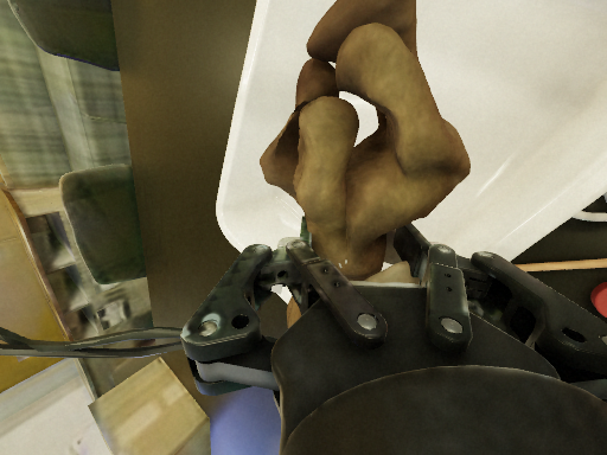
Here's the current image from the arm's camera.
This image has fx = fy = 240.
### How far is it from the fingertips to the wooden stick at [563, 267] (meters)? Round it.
0.20 m

